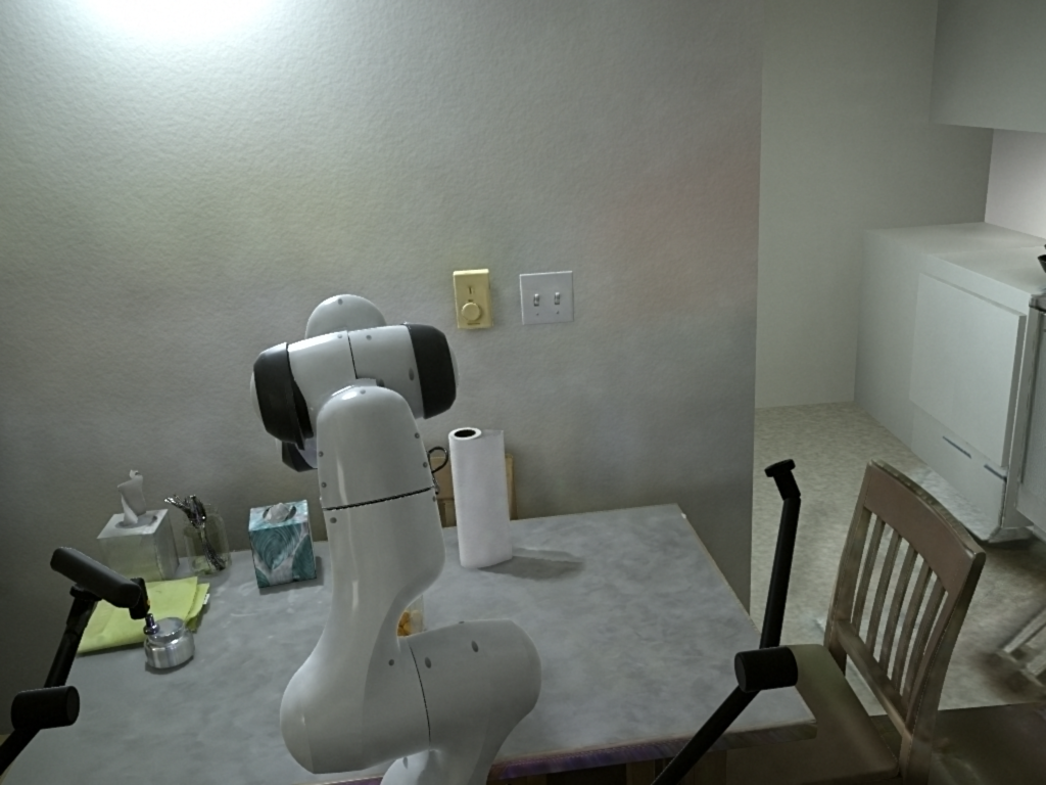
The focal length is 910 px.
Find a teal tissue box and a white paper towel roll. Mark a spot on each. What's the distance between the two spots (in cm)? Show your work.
Teal tissue box: pixel (275, 562), depth ≈ 180.4 cm
White paper towel roll: pixel (474, 480), depth ≈ 177.4 cm
Difference in the image plane ≈ 43.0 cm
Depth difference = 180.4 - 177.4 = 3.0 cm
Straight-line distance = √(difference in the image plane² + depth difference²) = √(43.0² + 3.0²) = 43.1 cm
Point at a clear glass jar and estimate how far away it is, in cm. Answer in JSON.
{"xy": [207, 556], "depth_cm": 184.0}
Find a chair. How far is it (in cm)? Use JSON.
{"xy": [819, 757], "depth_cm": 169.7}
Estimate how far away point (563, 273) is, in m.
2.00
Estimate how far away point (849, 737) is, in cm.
174.3
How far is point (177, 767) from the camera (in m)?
1.34
